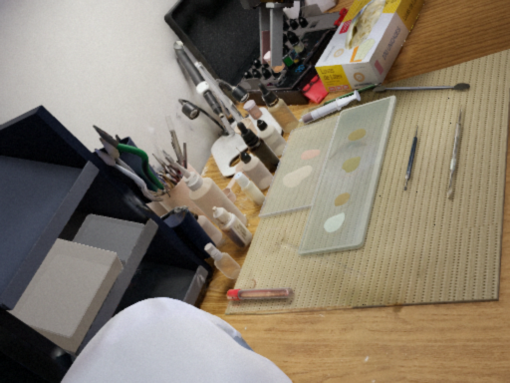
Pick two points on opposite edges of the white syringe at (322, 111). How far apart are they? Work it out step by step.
True size ≈ 10.4 cm
Edge pixels: (302, 121), (358, 94)
Size in pixels = √((358 - 302)² + (121 - 94)²) = 62 px
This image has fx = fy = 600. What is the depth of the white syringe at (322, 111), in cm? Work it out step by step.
Depth = focal length × true size / size in pixels = 600 × 10.4 / 62 = 100.6 cm
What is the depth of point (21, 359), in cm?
71.7
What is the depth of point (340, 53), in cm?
101.2
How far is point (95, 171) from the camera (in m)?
0.757
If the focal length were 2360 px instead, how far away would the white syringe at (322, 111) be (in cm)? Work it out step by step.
Depth = focal length × true size / size in pixels = 2360 × 10.4 / 62 = 395.9 cm
